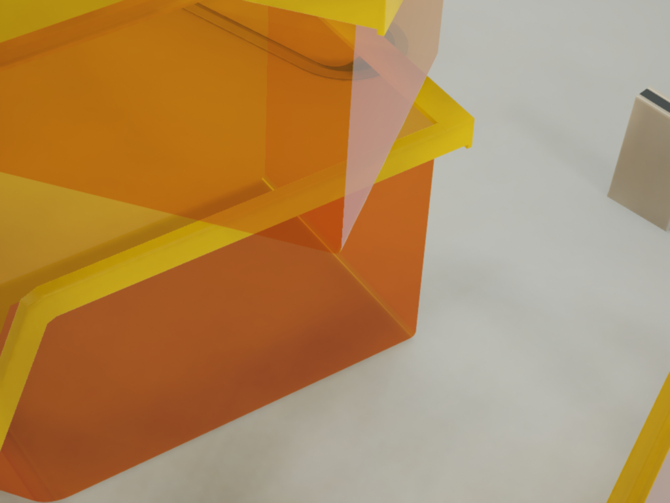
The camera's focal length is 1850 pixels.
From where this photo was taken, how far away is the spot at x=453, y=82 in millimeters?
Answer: 976
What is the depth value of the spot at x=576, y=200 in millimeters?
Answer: 909
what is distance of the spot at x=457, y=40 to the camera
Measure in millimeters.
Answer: 1003
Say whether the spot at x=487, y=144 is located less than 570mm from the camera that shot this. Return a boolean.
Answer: False
